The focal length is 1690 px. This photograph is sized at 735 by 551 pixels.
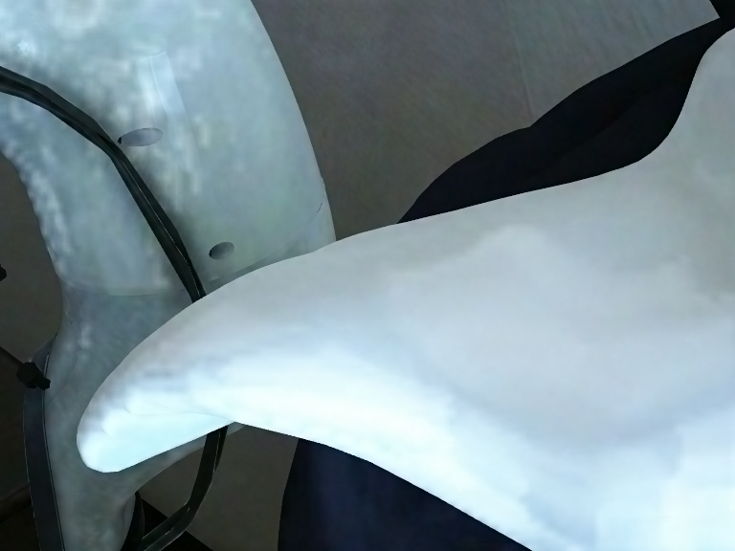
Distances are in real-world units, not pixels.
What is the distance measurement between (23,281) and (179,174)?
4.164 ft

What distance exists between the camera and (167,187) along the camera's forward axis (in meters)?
0.596

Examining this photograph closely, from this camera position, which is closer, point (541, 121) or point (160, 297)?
point (541, 121)

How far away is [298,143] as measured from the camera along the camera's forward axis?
2.068 feet

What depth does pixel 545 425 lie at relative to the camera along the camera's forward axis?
9.34 inches

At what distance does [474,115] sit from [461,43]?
56mm

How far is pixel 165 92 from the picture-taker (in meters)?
0.586

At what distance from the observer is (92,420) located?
30.0cm

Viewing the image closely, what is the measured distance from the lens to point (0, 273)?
1.959ft

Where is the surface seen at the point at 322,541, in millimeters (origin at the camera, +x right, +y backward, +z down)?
(-9, -358, 56)

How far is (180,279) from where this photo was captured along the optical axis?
2.008 feet

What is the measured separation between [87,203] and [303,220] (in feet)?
0.268

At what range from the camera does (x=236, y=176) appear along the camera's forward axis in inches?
23.80

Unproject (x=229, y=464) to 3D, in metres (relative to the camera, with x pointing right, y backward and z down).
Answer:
(-0.139, -1.703, 0.190)

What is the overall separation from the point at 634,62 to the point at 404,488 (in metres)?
0.115

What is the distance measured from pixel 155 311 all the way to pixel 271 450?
1.032m

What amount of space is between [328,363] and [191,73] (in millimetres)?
343

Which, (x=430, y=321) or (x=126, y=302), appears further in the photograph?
(x=126, y=302)

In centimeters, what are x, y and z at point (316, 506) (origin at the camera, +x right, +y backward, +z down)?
(-1.1, -36.1, 4.9)

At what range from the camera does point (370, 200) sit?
138.4 cm

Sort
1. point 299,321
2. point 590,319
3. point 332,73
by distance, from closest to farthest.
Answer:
point 590,319, point 299,321, point 332,73

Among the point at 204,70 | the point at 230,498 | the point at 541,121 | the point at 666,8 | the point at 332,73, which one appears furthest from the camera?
the point at 230,498

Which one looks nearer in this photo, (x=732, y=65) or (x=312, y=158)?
(x=732, y=65)
